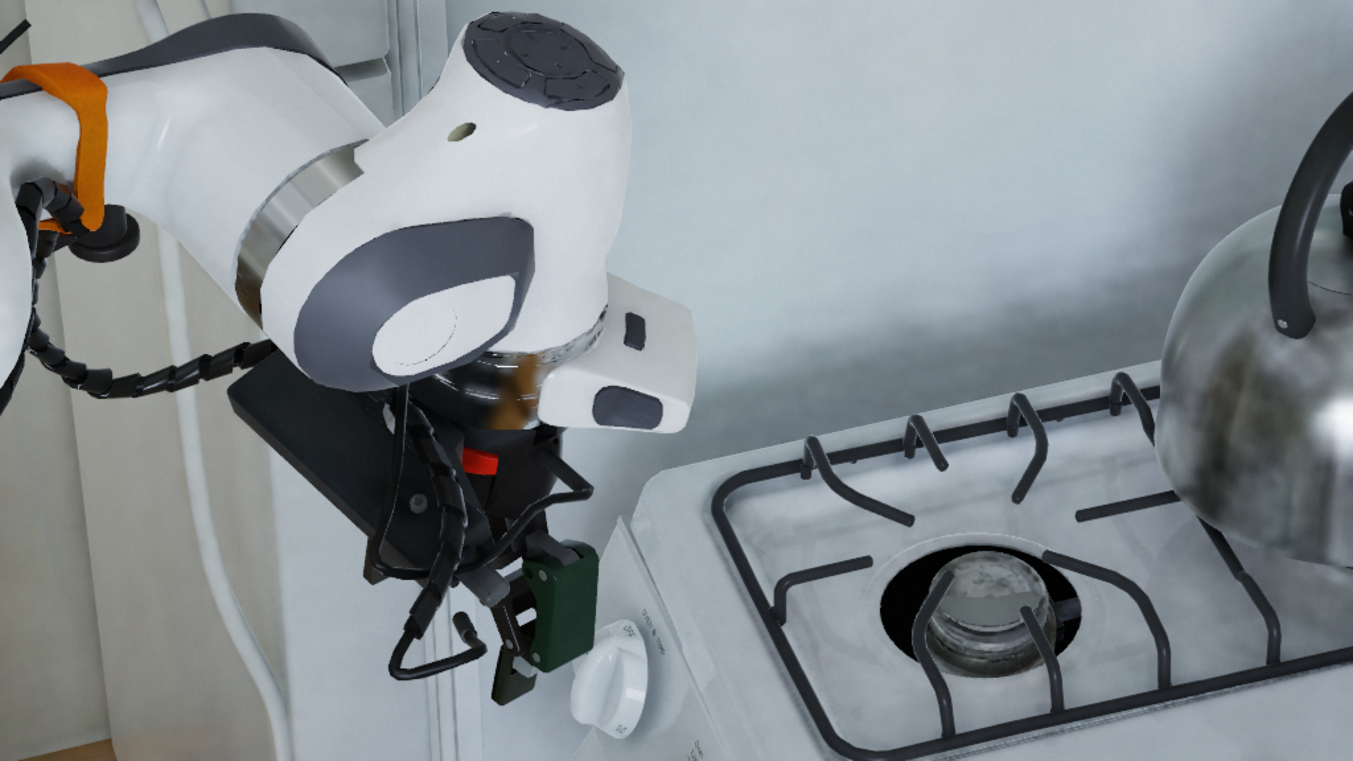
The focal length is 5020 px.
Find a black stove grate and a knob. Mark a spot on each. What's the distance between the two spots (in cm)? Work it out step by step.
Black stove grate: pixel (1192, 688), depth ≈ 247.9 cm
Knob: pixel (619, 658), depth ≈ 256.4 cm
Gap in the image plane ≈ 28.4 cm
Depth gap = 256.4 − 247.9 = 8.5 cm
Total distance = √(gap in the image plane² + depth gap²) = √(28.4² + 8.5²) = 29.6 cm
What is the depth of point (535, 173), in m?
2.06
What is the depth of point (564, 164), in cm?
206.2
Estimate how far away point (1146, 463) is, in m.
2.66
